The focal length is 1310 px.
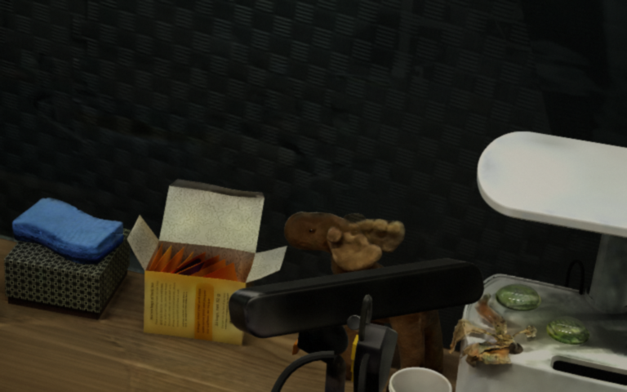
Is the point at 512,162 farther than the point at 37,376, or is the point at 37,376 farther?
the point at 37,376

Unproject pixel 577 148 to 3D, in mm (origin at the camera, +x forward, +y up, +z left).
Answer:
(1208, 44, -243)

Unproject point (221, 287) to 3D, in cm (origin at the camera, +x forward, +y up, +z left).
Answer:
(139.6, -9.7, 9.8)

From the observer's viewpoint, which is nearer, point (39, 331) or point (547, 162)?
point (547, 162)

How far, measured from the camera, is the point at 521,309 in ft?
4.157

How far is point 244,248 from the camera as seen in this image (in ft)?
4.765

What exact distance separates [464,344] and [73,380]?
16.20 inches

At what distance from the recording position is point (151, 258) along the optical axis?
1.420 metres

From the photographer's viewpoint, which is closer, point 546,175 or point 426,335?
point 546,175

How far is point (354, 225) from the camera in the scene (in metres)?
1.353

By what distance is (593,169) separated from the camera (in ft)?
3.854

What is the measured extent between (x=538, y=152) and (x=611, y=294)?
0.171 metres

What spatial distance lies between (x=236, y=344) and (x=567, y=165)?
0.442m

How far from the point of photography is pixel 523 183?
1.147m

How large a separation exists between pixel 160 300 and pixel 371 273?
59.1 centimetres

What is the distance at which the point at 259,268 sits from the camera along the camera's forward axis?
4.640 ft

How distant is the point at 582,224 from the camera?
3.613ft
